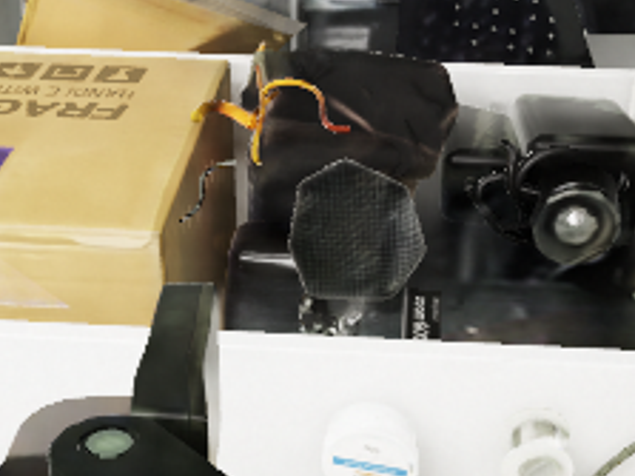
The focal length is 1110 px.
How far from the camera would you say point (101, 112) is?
0.942m

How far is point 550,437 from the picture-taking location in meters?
0.667

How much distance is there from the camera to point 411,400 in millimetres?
685

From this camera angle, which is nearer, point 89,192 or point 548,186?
point 89,192

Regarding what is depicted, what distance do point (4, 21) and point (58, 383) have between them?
2.833 ft

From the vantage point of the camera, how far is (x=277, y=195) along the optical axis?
94.4 centimetres

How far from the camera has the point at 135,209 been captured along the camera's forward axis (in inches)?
31.78

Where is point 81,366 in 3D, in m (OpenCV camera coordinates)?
(-0.146, 0.079, 0.694)

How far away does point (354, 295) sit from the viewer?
0.865 meters

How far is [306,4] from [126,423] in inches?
53.84

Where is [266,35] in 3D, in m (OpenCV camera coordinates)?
(-0.059, -0.235, 1.290)

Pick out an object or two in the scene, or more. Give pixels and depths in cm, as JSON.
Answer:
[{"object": "empty spool", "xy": [539, 474], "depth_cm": 67.3}, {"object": "black boxy equipment", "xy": [533, 166], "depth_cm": 89.8}]

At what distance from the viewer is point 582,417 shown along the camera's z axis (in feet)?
2.233

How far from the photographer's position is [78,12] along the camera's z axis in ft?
4.114

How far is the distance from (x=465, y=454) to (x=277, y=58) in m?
0.411

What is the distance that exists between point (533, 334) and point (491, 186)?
151 millimetres

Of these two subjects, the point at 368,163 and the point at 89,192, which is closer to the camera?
the point at 89,192
